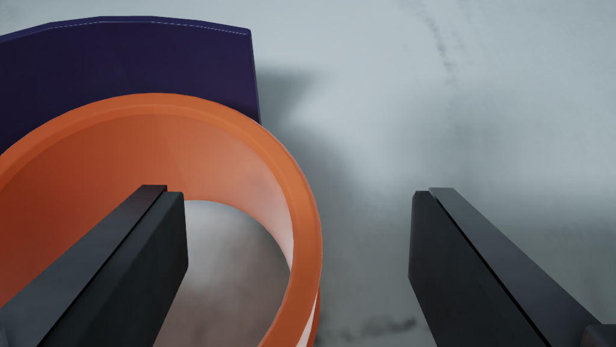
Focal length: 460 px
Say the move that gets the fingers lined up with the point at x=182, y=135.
1 inch to the left, then 0 inches up.
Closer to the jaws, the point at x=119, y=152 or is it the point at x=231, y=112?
The point at x=231, y=112.
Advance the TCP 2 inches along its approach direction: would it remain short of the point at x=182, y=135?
No.
